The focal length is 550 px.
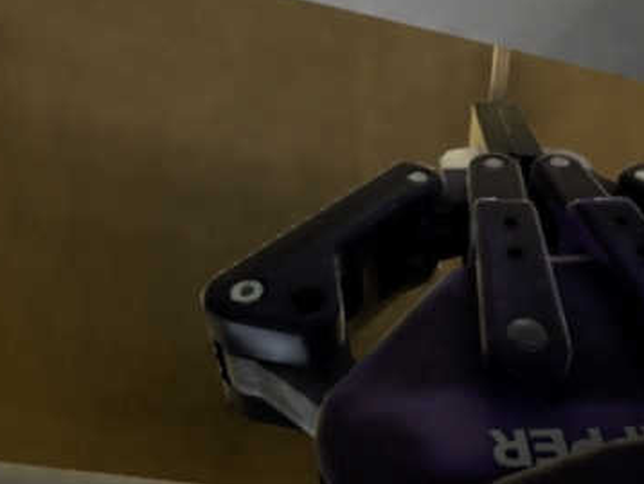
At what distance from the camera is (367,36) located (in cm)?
18.5

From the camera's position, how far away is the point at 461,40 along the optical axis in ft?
0.594

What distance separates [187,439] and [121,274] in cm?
12.4

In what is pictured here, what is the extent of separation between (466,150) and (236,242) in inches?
5.17

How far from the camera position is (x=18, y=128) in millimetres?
223

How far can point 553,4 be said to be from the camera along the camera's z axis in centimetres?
6.7

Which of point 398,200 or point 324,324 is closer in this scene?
point 324,324

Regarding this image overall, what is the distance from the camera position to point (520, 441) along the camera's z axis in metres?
0.068

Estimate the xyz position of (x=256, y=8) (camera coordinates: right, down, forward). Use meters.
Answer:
(-0.021, -0.078, 0.184)

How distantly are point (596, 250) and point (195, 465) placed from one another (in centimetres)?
31.6

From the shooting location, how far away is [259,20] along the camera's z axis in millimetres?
186

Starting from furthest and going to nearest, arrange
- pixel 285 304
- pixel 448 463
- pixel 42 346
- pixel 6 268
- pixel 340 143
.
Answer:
pixel 42 346
pixel 6 268
pixel 340 143
pixel 285 304
pixel 448 463

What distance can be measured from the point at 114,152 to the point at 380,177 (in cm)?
14.1

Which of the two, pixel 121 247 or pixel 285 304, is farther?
pixel 121 247

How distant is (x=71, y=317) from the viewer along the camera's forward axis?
283 millimetres

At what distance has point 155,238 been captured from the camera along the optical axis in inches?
9.78

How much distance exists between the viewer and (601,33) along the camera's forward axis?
0.224ft

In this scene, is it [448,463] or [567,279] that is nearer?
[448,463]

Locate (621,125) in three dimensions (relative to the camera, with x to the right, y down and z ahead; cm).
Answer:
(11.4, -4.4, 19.2)

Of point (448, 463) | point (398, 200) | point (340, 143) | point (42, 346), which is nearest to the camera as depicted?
point (448, 463)

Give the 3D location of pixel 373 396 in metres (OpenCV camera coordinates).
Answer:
(0.007, 0.021, 0.077)

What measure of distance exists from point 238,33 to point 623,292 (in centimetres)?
15.4

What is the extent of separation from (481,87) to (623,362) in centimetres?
13.7
